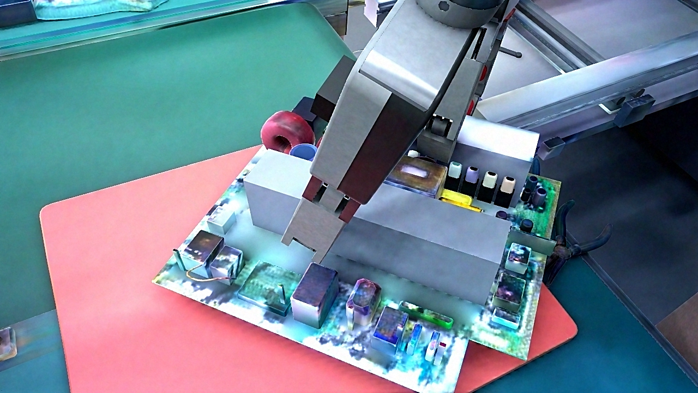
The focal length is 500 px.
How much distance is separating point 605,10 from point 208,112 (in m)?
0.91

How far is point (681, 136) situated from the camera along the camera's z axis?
5.001ft

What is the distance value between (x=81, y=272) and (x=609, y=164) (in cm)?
166.1

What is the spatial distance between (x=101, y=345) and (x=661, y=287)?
144.7 centimetres

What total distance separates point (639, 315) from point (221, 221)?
1.517ft

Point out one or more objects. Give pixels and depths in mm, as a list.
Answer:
- needle nose pliers (558, 255): 571 mm
- metal rail (648, 59): 812 mm

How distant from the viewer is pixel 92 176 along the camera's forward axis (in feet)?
2.04

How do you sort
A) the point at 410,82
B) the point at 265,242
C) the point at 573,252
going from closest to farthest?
the point at 410,82 < the point at 265,242 < the point at 573,252

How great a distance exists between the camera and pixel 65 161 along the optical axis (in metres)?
0.63

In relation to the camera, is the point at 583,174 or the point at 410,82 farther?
the point at 583,174

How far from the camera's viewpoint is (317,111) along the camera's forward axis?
0.34m

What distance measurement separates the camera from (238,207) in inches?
21.34

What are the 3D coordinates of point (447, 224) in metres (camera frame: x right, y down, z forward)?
(0.087, 0.024, 0.439)

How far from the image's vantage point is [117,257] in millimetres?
535

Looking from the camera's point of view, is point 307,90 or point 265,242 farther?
point 307,90

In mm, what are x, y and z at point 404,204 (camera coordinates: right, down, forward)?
(51, 8, 454)

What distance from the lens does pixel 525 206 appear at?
543mm

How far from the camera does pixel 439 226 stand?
43.7 cm
